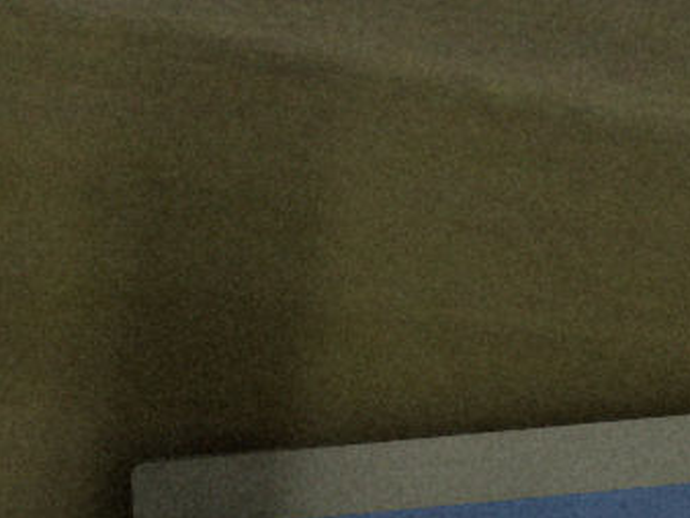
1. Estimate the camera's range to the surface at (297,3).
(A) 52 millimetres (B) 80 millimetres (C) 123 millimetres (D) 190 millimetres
(C) 123 millimetres
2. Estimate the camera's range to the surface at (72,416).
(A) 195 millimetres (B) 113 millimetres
(B) 113 millimetres
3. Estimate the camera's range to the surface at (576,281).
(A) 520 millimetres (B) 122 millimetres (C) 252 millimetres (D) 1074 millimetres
(B) 122 millimetres
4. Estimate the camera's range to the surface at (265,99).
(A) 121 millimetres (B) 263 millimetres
(A) 121 millimetres
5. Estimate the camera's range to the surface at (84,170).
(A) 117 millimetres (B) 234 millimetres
(A) 117 millimetres
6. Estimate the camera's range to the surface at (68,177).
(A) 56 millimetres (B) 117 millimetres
(B) 117 millimetres
